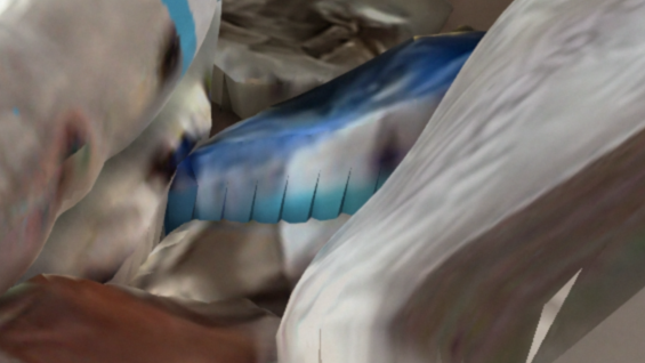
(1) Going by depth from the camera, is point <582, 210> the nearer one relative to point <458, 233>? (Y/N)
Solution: Y.
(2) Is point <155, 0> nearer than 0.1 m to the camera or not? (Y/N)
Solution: N.
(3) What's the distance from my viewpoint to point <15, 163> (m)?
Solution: Somewhere near 0.239 m.
